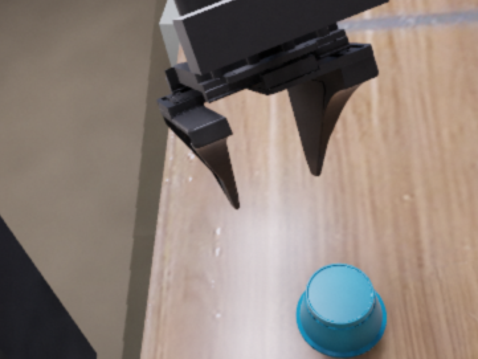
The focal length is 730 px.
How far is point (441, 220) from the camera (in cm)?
65.6
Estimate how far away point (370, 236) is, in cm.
66.0
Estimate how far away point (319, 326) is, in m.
0.583
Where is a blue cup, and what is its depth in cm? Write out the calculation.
Position in the image: (340, 304)
Opposite edges: (323, 353), (364, 271)
Size in pixels = sqrt((364 - 323)**2 + (353 - 271)**2) = 92 px
Actual size ~ 7.6 cm
Depth = focal length * actual size / size in pixels = 730 * 7.6 / 92 = 60.3 cm
